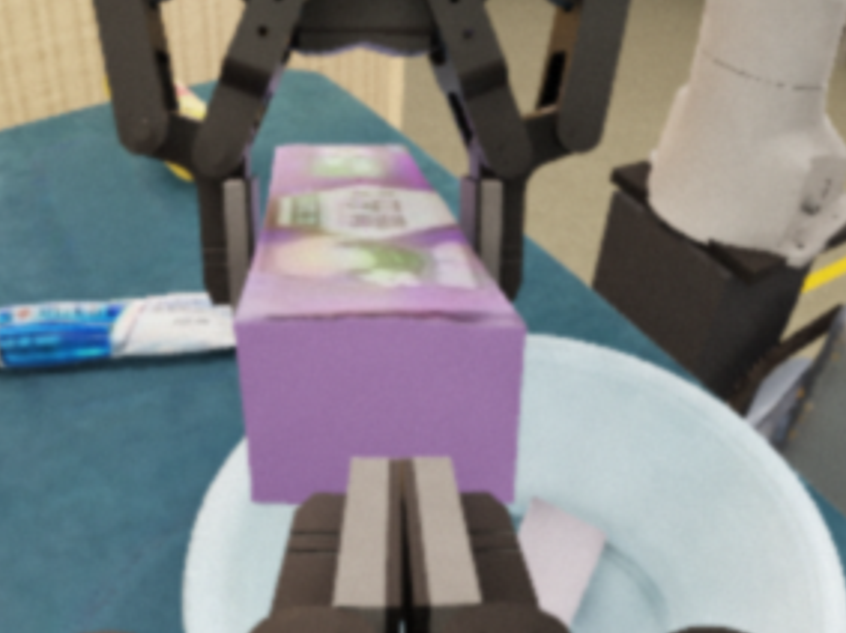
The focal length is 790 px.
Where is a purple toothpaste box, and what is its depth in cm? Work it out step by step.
Pixel: (420, 317)
Edge pixels: (233, 325), (525, 325)
Size in the image = 525 − 233 = 292 px
Real size ≈ 5.4 cm
Depth = focal length × real size ÷ size in the image = 790 × 5.4 ÷ 292 = 14.6 cm
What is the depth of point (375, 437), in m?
0.151
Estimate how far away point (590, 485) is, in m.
0.380
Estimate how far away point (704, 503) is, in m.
0.338
